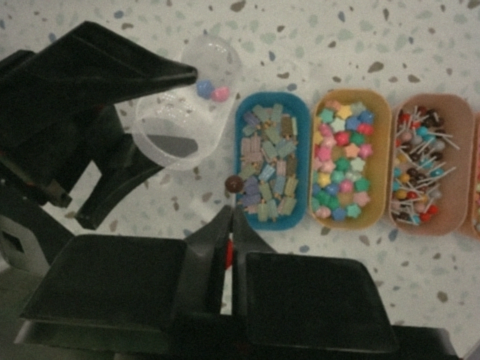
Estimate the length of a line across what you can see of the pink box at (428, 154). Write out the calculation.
Real size ≈ 19.4 cm
Opposite edges: (421, 235), (434, 93)
Size in the image = sqrt((434 - 421)^2 + (235 - 93)^2) = 143 px
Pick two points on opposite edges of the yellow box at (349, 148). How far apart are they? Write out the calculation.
Real size ≈ 19.5 cm
Opposite edges: (346, 229), (352, 89)
Size in the image = sqrt((352 - 346)^2 + (229 - 89)^2) = 140 px
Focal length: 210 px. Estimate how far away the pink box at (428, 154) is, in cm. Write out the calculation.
Distance from the camera = focal length * real size / size in the image = 210 * 19.4 / 143 = 28.5 cm
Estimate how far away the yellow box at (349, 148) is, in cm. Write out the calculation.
Distance from the camera = focal length * real size / size in the image = 210 * 19.5 / 140 = 29.2 cm
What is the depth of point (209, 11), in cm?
32.8
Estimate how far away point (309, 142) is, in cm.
28.5
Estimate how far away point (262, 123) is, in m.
0.323
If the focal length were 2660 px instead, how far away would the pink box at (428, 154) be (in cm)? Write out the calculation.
Distance from the camera = focal length * real size / size in the image = 2660 * 19.4 / 143 = 360.9 cm
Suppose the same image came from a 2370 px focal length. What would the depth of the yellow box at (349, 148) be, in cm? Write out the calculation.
Distance from the camera = focal length * real size / size in the image = 2370 * 19.5 / 140 = 330.1 cm
